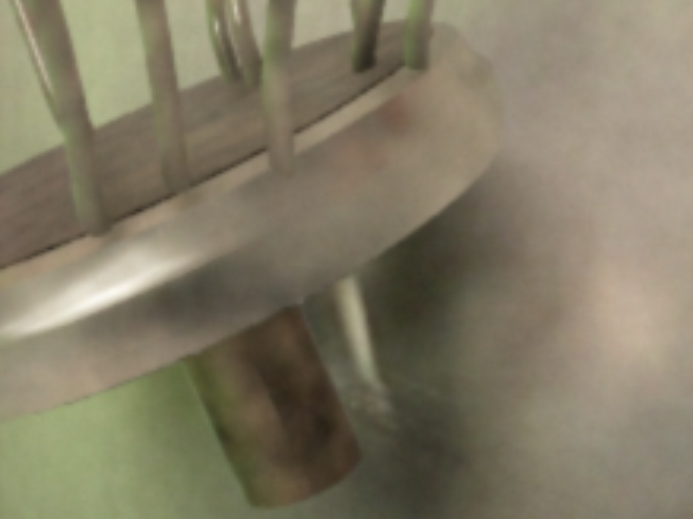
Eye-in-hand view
Query: Would the surface at (330, 473) be farther from the viewpoint than the surface at (185, 188)?
[a] No
[b] Yes
Result: [b] Yes
Query: If I'm looking through this camera, how far away is the wire whisk at (223, 264)?
[a] 94 mm
[b] 25 mm
[c] 49 mm
[d] 183 mm
Result: [d] 183 mm
Query: Distance from camera to the surface at (156, 87): does it exceed 300 mm?
[a] Yes
[b] No
Result: [b] No
